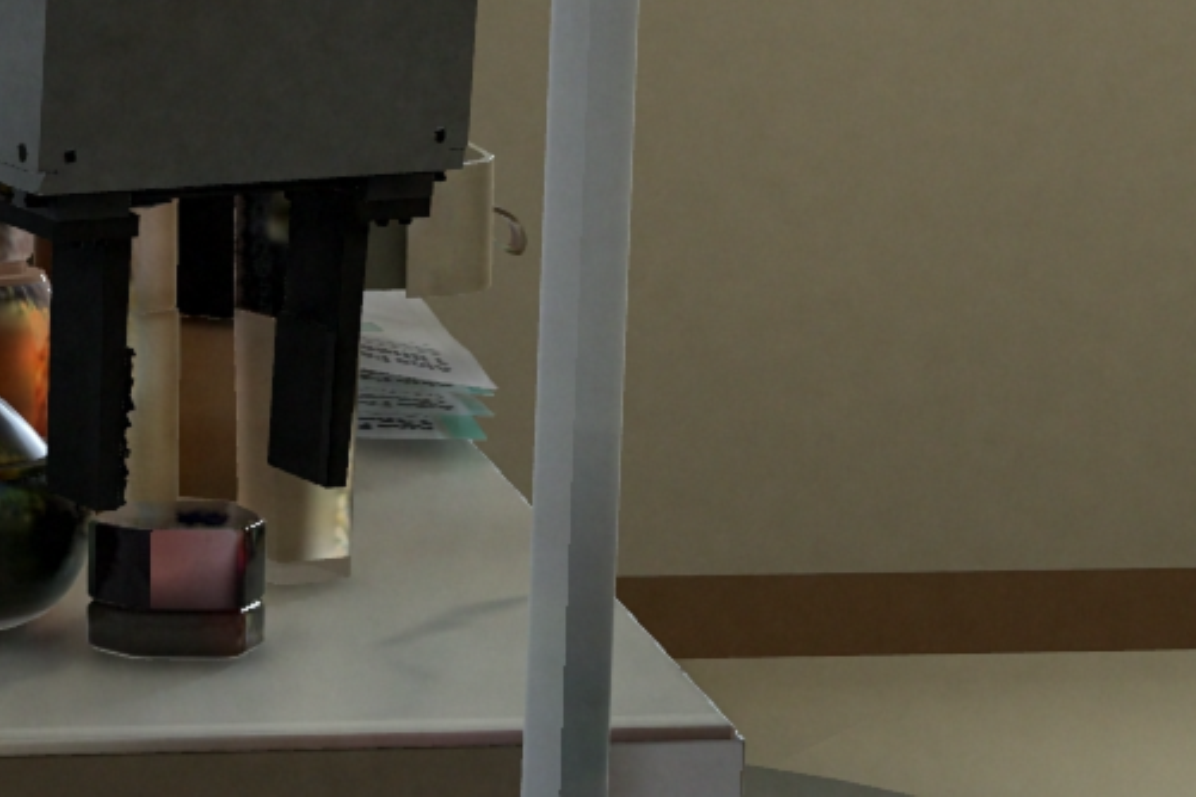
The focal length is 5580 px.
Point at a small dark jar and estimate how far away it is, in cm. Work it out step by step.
Pixel: (173, 552)
Opposite edges: (88, 579), (264, 579)
Span in pixels = 264 - 88 = 176 px
Actual span ≈ 5.0 cm
Depth = focal length * actual span / span in pixels = 5580 * 5.0 / 176 = 158.5 cm
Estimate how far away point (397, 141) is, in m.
1.578
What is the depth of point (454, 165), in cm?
159.1
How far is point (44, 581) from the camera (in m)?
1.596
